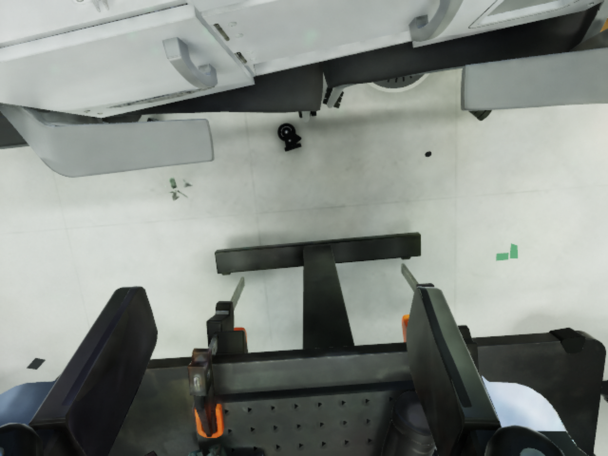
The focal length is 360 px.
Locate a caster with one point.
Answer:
(285, 129)

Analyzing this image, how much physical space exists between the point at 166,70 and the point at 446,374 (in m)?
0.42

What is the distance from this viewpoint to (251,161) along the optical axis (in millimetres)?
1079

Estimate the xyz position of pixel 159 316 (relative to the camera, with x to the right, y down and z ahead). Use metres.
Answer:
(-0.479, 0.294, 1.197)

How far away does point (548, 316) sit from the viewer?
116.7 cm

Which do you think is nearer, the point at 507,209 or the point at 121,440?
the point at 121,440

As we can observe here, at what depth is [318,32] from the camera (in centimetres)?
37.7

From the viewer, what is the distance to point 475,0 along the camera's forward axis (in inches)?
14.98

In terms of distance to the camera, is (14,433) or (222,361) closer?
(14,433)

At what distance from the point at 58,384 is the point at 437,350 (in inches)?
3.08

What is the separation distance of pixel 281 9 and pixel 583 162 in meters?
1.13

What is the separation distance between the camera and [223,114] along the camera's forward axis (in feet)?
3.45

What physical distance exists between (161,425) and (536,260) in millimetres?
1144

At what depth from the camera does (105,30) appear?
0.28m

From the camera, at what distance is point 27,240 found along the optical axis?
3.769 feet

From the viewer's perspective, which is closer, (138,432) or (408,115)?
(138,432)

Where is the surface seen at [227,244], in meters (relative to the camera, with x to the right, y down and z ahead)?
(-0.240, 0.052, 1.137)

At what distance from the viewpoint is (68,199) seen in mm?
1117
